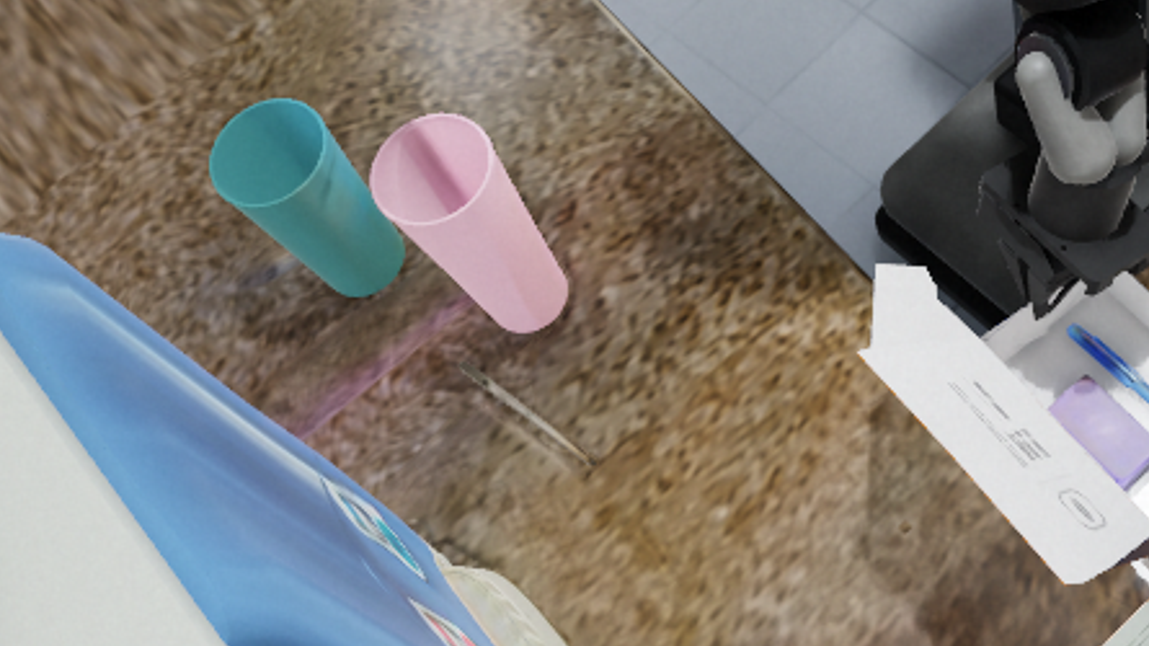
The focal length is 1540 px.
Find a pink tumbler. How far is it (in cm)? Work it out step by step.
Position in the image: (422, 161)
Opposite edges: (438, 263), (513, 184)
Apparent span = √((513 - 438)² + (263 - 184)²) = 109 px
True span ≈ 7.2 cm
Depth = focal length · true span / apparent span = 1540 · 7.2 / 109 = 101.7 cm
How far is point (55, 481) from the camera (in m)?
0.587
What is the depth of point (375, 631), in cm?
67.4
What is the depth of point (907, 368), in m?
0.883
